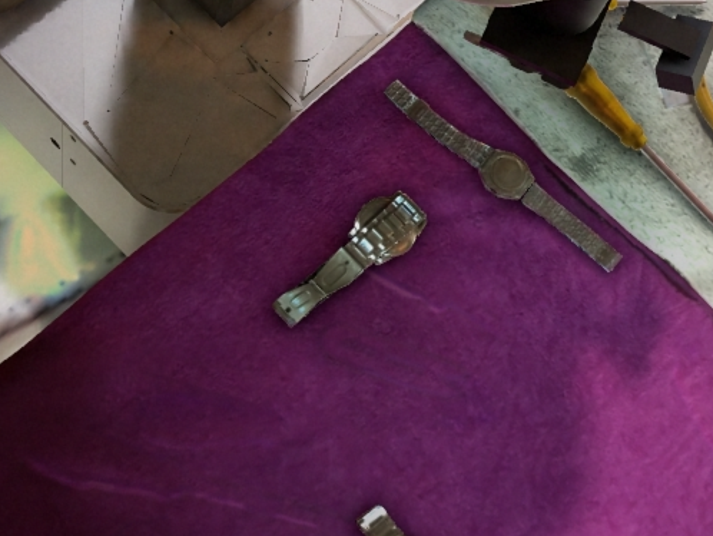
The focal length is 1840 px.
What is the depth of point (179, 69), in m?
1.83
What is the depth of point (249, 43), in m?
1.85
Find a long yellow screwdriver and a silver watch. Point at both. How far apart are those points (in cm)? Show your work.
Long yellow screwdriver: pixel (610, 112), depth ≈ 128.7 cm
Silver watch: pixel (504, 178), depth ≈ 127.4 cm
Difference in the image plane ≈ 8.8 cm
Depth difference = 128.7 - 127.4 = 1.3 cm
Straight-line distance = √(difference in the image plane² + depth difference²) = √(8.8² + 1.3²) = 8.9 cm
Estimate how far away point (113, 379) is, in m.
1.19
